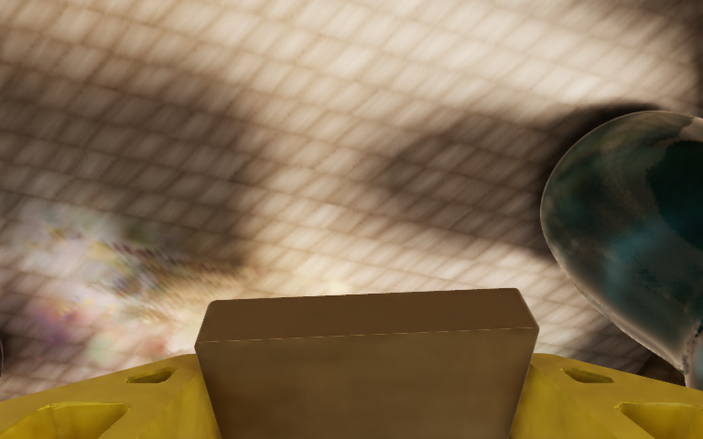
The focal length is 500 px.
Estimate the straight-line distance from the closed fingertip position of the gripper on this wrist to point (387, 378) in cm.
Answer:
1.2

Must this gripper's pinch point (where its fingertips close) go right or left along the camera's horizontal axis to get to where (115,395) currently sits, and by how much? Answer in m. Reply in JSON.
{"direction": "left", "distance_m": 0.032}

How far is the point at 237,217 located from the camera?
164 mm

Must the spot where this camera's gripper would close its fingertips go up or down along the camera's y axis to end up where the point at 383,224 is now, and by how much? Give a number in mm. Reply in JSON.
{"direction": "up", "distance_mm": 26}

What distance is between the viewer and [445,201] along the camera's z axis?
166 millimetres

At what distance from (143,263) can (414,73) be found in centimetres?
10.9

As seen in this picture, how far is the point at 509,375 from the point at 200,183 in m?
0.11

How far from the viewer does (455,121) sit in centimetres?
15.3

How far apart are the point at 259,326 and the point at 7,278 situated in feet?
0.47

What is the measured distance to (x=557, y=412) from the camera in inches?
2.60

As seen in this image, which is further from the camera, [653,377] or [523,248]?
[653,377]

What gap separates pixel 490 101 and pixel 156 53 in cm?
9.6

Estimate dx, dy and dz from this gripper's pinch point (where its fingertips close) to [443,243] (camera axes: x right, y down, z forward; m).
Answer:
(0.029, -0.019, 0.089)

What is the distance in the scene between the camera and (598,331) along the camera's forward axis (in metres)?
0.20

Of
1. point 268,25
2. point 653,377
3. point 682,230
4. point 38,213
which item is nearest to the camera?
point 682,230

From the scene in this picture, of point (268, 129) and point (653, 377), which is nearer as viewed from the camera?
point (268, 129)

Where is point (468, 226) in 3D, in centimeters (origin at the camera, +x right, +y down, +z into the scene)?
(4.0, 0.2, 17.1)

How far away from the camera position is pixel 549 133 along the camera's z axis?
15.6 cm

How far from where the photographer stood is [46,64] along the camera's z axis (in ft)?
0.45

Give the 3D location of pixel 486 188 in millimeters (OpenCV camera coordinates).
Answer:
(44, -10, 164)

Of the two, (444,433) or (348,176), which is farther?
(348,176)

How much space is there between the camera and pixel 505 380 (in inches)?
2.97

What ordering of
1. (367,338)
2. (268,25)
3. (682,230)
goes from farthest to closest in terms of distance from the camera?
(268,25) > (682,230) > (367,338)

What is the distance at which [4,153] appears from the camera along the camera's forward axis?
14.9cm

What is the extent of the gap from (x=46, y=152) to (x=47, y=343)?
77 millimetres

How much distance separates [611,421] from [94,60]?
0.475 ft

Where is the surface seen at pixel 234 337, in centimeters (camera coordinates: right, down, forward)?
(-1.6, 1.6, 6.9)
